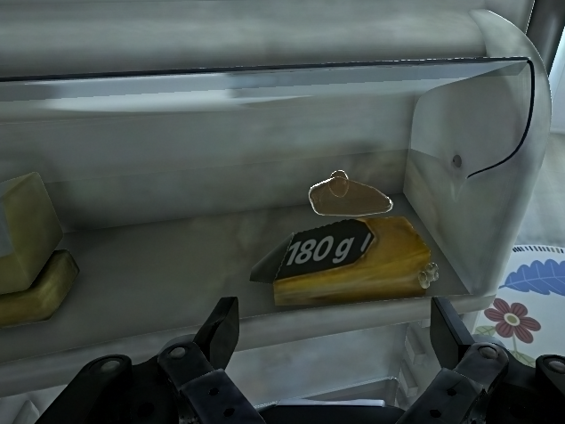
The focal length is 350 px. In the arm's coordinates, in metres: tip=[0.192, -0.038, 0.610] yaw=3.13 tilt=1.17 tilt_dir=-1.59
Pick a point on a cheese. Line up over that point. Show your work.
Cheese: at (38, 305)
Where the gripper would land: below the image
Offset right in the image ≈ -0.157 m
Offset up in the image ≈ 0.010 m
Image right, in the arm's axes = (cos(yaw), sin(yaw)) = (cos(3.13), sin(3.13)) = (-1.000, 0.012)
Image up, in the arm's axes = (-sin(yaw), cos(yaw)) = (-0.012, -1.000)
Move = offset right * image right + offset up * image up = -0.157 * (-1.000, 0.012) + 0.010 * (-0.012, -1.000) = (0.157, -0.012) m
Target = tip + move = (0.192, -0.038) + (0.157, -0.012) = (0.349, -0.050) m
Distance to move = sqrt(0.157^2 + (-0.012)^2) = 0.157 m
Already lined up (within 0.02 m)? 0.157 >= 0.02, so no
